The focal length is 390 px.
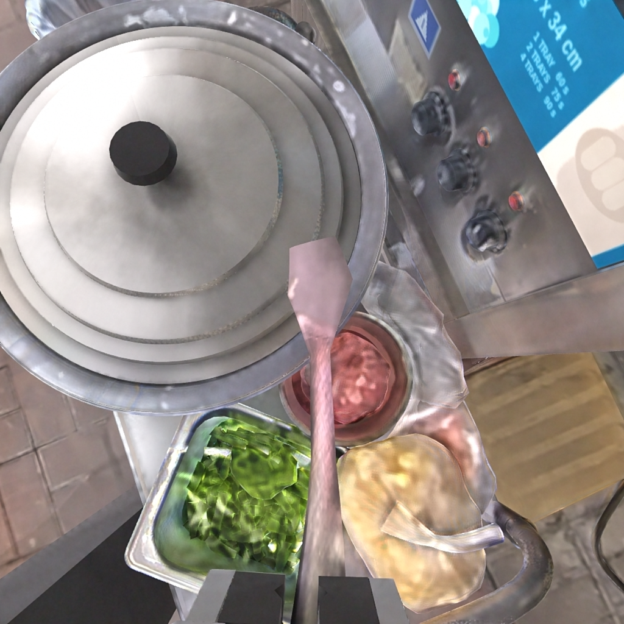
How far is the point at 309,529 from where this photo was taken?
0.083 m

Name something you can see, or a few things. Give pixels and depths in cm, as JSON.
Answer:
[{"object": "pink utensil", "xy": [323, 545], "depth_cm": 7.9}]

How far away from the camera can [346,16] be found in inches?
21.10

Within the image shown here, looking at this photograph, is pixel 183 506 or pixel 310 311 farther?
pixel 183 506

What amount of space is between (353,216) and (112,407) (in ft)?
0.668

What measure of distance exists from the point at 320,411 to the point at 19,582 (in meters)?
0.503

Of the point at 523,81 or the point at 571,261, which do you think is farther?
the point at 571,261

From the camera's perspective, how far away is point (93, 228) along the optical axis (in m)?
0.248

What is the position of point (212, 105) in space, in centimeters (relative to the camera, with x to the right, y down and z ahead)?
(-6.6, -13.8, 26.1)

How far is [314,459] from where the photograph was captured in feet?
0.310

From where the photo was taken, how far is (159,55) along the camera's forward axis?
0.277m

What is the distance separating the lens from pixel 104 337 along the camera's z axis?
0.254 m

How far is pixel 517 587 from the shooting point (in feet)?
0.937

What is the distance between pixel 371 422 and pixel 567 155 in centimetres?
26.3

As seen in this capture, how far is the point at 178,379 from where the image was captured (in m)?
0.257

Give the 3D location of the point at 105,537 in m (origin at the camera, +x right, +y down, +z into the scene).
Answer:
(-0.238, 0.260, 0.453)

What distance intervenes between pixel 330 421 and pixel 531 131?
0.304 metres

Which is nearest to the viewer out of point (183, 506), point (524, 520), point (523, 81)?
point (523, 81)
